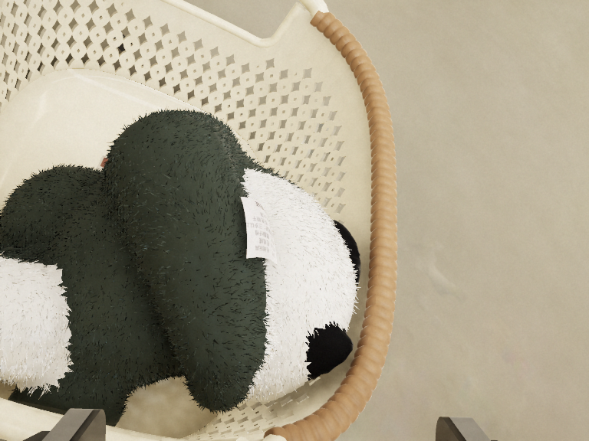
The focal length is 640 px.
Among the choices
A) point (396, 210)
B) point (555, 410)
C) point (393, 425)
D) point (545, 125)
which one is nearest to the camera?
point (396, 210)

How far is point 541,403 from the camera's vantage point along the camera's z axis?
0.486m

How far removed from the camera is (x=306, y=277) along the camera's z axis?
0.277m

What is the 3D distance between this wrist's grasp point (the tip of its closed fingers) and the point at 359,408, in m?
0.127

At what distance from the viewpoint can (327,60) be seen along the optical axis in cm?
40.5

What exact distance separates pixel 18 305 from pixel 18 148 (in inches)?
6.31

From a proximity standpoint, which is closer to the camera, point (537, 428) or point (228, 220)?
point (228, 220)

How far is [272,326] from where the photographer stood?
26.0 centimetres

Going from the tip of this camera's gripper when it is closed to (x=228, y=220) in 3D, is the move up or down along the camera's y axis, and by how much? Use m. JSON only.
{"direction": "up", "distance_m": 0.052}

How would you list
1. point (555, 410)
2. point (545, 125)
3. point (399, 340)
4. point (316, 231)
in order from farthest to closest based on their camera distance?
point (545, 125) → point (555, 410) → point (399, 340) → point (316, 231)

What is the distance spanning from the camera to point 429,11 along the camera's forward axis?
2.323ft

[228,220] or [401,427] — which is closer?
[228,220]

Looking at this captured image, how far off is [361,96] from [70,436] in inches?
11.92

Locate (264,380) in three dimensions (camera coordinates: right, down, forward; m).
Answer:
(-0.013, 0.070, 0.278)

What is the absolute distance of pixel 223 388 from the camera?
253 mm

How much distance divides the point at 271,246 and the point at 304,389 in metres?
0.086

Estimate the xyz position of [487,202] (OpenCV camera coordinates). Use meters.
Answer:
(0.176, -0.016, 0.581)

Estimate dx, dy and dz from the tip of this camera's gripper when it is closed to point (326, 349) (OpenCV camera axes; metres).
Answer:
(0.019, 0.004, 0.134)

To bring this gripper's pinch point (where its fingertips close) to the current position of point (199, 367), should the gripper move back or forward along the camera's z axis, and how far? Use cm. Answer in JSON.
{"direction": "forward", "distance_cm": 10.2}

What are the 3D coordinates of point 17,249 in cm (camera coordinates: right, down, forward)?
(-12.1, 1.3, 27.9)

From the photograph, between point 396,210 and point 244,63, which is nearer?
point 396,210

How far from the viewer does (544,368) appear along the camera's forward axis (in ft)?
1.662

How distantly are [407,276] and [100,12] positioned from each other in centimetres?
28.4

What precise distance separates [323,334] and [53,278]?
11.5cm

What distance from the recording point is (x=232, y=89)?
1.437 ft

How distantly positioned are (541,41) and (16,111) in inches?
25.96

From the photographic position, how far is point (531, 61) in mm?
765
